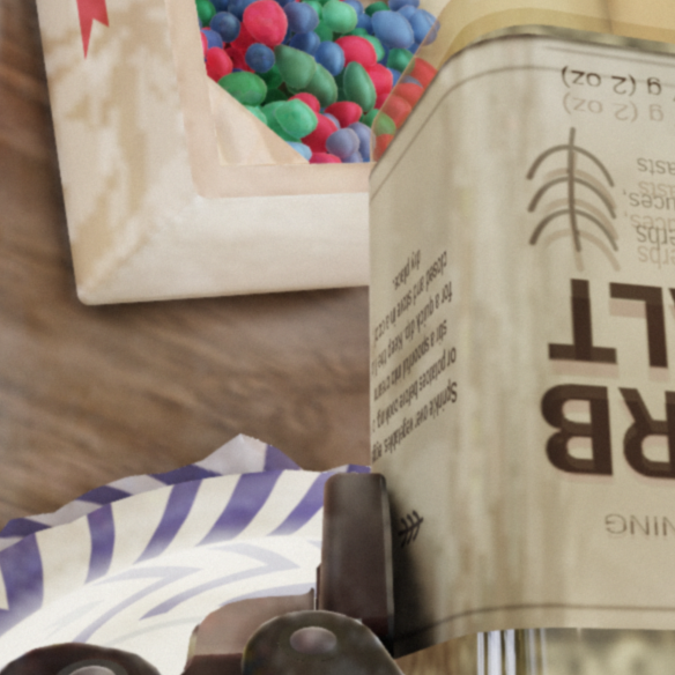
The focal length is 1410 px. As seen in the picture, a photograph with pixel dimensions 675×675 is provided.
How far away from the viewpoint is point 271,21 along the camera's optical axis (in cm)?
26.4

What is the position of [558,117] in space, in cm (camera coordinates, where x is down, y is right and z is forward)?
(-2.2, 2.3, 14.4)

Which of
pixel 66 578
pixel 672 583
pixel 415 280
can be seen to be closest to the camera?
pixel 672 583

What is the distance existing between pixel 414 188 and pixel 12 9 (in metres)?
0.134

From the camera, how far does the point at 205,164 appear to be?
204 mm

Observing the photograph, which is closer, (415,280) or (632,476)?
(632,476)

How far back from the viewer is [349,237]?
240 millimetres

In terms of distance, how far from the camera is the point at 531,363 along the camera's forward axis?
0.135 meters

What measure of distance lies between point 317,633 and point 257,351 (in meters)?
0.152

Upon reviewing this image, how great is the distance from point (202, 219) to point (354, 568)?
0.285 ft

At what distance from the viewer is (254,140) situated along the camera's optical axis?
209 millimetres

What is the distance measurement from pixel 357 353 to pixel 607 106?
13.8 cm

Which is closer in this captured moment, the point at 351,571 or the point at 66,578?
the point at 351,571

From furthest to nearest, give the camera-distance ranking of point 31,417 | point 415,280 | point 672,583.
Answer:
point 31,417, point 415,280, point 672,583

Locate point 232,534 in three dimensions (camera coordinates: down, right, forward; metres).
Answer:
(0.030, -0.016, 0.218)

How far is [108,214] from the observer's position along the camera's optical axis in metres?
0.237

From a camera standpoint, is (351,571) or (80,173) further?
(80,173)

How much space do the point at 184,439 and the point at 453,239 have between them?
0.126 m

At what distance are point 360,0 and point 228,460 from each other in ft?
0.364

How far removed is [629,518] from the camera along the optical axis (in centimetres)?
13.2

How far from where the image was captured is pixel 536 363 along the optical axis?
0.135 m

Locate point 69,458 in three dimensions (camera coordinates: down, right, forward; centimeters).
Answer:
(2.1, -4.7, 25.0)

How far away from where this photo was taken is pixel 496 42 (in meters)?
0.147
